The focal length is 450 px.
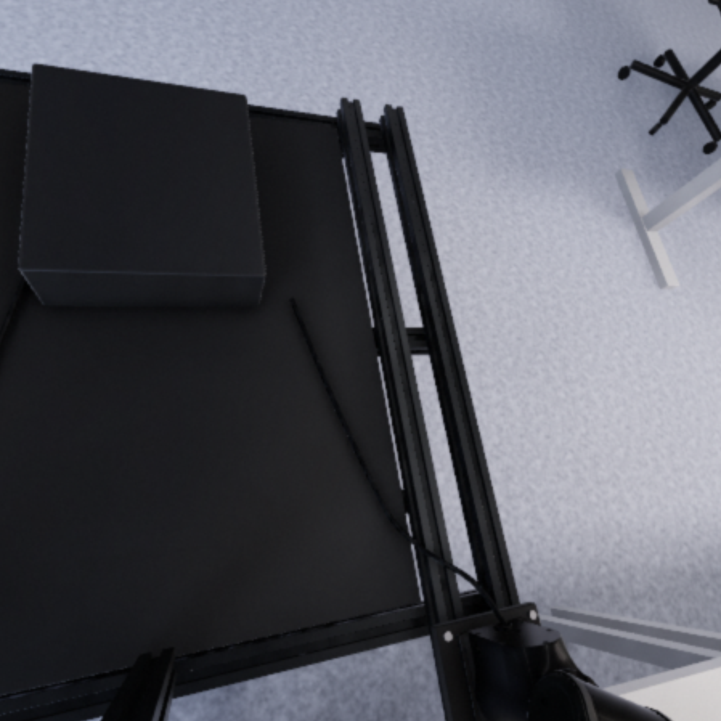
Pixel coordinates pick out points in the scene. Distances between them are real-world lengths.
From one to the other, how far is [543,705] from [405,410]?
0.986ft

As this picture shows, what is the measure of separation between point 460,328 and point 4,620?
1.394 m

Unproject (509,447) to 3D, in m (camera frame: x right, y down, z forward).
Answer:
(0.478, 0.283, 1.435)

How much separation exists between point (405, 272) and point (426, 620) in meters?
1.236

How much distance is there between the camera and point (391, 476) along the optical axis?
0.522m

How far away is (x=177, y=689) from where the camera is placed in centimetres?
38.5

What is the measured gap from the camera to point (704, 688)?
1.729 feet

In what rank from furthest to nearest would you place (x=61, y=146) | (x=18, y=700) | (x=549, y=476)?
1. (x=549, y=476)
2. (x=61, y=146)
3. (x=18, y=700)

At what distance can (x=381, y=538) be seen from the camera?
490 millimetres

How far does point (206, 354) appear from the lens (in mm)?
507

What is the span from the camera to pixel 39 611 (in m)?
0.371

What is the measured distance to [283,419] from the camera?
50.6 centimetres

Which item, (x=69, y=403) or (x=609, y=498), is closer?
(x=69, y=403)

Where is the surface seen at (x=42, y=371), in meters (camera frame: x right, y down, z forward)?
(-0.324, 0.013, 0.446)

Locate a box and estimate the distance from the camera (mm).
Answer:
(154, 162), 499 mm

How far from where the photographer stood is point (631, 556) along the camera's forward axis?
1425 millimetres

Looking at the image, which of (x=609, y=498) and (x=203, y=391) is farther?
(x=609, y=498)

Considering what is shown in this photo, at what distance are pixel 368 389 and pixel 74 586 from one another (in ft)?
1.185
